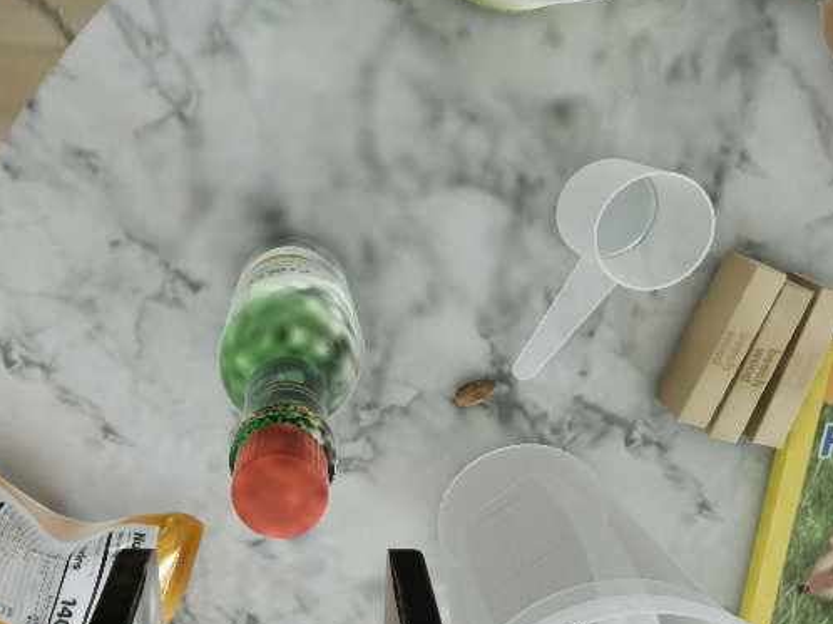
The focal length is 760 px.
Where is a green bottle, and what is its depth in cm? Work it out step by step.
Pixel: (271, 322)
Edges: (217, 352), (362, 367)
Size in the image = √((362 - 217)² + (367 - 352)²) = 146 px
Real size ≈ 4.9 cm
Depth = focal length × real size / size in the image = 760 × 4.9 / 146 = 25.5 cm
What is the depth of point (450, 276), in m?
0.347
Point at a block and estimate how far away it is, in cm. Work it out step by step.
Pixel: (726, 414)
Edges: (716, 438), (803, 287)
Size in the image = √((803 - 716)² + (438 - 287)²) = 174 px
Real size ≈ 7.5 cm
Depth = focal length × real size / size in the image = 760 × 7.5 / 174 = 32.8 cm
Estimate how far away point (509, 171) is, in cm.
33.3
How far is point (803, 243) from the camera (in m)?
0.343
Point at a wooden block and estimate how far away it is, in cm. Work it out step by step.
Pixel: (710, 372)
Edges: (676, 419), (758, 261)
Size in the image = √((758 - 676)² + (419 - 261)²) = 178 px
Real size ≈ 7.6 cm
Depth = focal length × real size / size in the image = 760 × 7.6 / 178 = 32.4 cm
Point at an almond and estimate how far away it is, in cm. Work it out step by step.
Pixel: (475, 387)
Edges: (456, 400), (494, 381)
Size in the image = √((494 - 456)² + (400 - 381)²) = 42 px
Real size ≈ 2.0 cm
Depth = focal length × real size / size in the image = 760 × 2.0 / 42 = 36.2 cm
